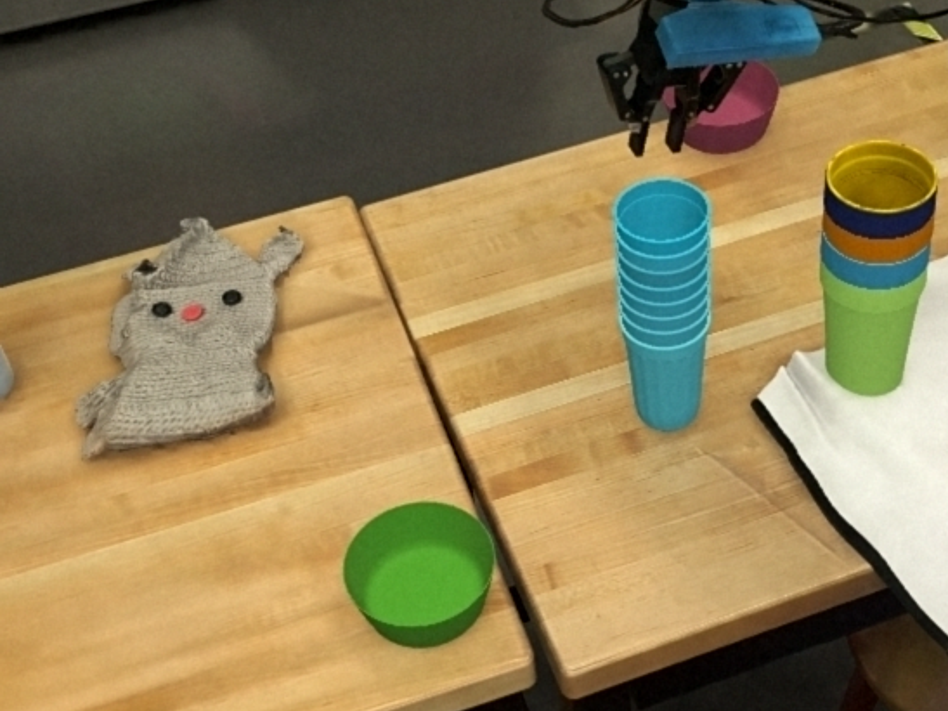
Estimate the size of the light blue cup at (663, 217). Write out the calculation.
True span ≈ 7.7 cm
Edge pixels: (613, 217), (708, 217)
Apparent span = 708 - 613 = 95 px
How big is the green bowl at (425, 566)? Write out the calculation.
True span ≈ 12.1 cm
Edge pixels: (370, 624), (475, 518)
Apparent span = √((475 - 370)² + (624 - 518)²) = 149 px
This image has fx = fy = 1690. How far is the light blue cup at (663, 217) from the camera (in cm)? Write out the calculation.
Depth = focal length × true span / apparent span = 1690 × 7.7 / 95 = 137.0 cm
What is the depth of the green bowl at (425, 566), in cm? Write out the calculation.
Depth = focal length × true span / apparent span = 1690 × 12.1 / 149 = 137.2 cm
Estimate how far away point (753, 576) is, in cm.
134.5
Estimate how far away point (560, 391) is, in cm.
150.2
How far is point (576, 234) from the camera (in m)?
1.649
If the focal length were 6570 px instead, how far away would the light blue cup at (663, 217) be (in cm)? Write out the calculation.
Depth = focal length × true span / apparent span = 6570 × 7.7 / 95 = 532.5 cm
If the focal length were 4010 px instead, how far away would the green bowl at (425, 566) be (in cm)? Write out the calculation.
Depth = focal length × true span / apparent span = 4010 × 12.1 / 149 = 325.6 cm
